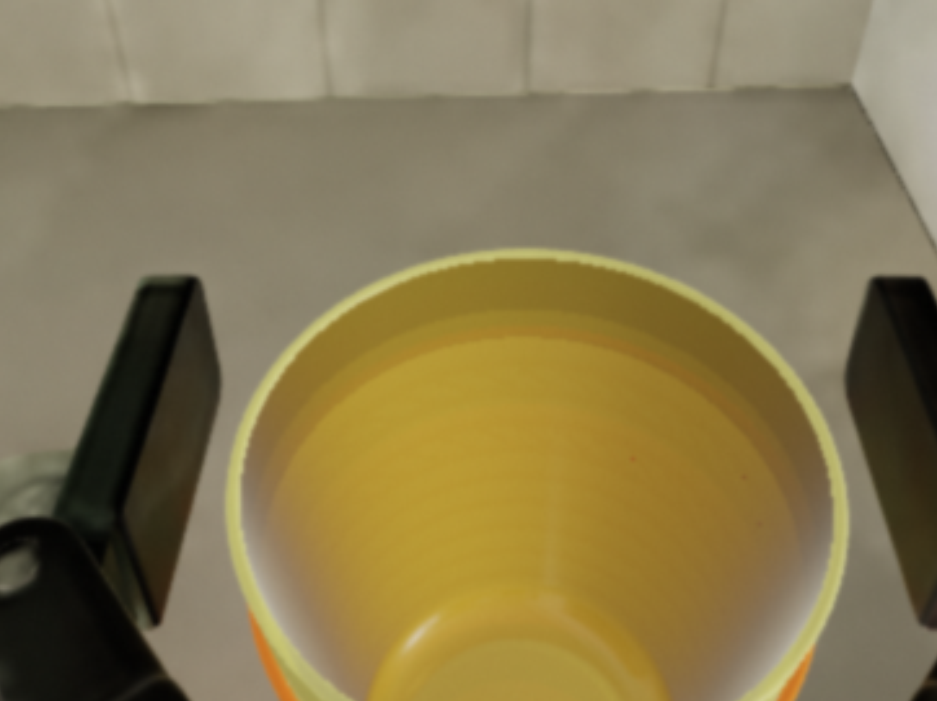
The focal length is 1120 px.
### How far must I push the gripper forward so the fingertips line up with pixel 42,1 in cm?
18.6 centimetres.

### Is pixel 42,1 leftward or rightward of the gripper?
Left.

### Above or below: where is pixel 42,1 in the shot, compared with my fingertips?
Above.

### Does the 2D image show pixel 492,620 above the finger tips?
No.

